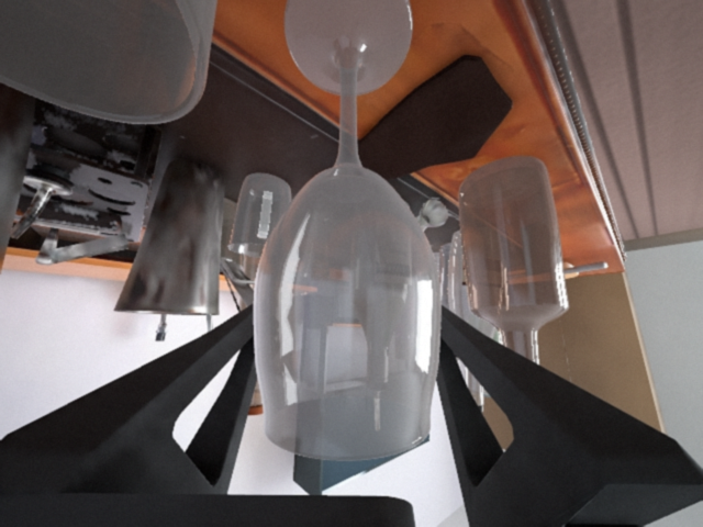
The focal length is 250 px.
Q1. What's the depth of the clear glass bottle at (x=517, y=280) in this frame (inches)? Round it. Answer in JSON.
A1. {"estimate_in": 9}

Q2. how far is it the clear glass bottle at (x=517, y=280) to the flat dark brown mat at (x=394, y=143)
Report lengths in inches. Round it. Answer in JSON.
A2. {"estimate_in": 7}

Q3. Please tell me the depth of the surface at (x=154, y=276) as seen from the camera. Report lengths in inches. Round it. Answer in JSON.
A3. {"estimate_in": 9}

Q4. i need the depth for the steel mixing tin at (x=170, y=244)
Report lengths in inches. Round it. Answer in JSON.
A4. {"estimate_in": 10}

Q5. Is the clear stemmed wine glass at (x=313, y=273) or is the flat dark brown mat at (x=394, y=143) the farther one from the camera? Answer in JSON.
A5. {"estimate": "flat dark brown mat"}

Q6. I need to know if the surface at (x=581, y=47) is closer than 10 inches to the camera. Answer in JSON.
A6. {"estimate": false}

